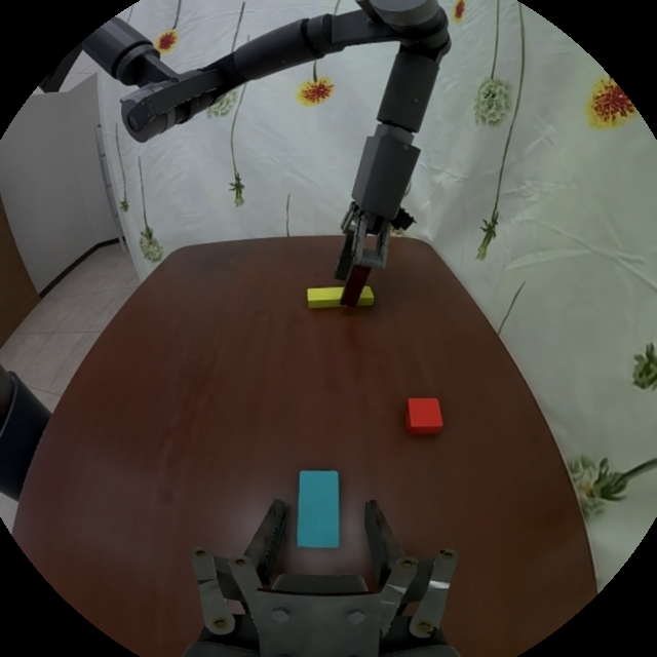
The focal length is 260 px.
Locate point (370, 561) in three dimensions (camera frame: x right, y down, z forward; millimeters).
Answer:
(29, 163, 130)

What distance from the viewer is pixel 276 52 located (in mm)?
166

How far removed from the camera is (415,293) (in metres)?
0.379

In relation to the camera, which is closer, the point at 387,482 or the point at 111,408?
the point at 387,482

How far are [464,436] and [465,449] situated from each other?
1.3 centimetres

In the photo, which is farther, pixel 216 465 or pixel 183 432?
pixel 183 432

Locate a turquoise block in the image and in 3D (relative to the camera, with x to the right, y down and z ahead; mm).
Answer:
(317, 493), at (-8, 118, 161)

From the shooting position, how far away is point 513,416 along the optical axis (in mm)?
213

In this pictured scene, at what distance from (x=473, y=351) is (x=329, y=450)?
210 mm

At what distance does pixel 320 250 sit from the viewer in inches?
19.27

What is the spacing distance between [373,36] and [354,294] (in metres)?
0.297

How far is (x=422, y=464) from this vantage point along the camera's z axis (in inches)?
7.38

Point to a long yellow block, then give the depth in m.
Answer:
(321, 299), 0.341 m

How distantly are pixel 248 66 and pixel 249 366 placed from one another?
36.4 cm

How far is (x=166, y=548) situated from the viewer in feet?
0.400

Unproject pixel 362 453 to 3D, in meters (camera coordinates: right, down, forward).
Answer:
(0.029, 0.104, 0.199)

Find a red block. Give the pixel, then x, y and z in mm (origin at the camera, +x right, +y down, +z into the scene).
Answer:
[426,419], at (84, 78, 204)

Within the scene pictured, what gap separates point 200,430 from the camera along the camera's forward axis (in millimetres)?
209

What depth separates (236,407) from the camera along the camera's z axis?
0.231 meters
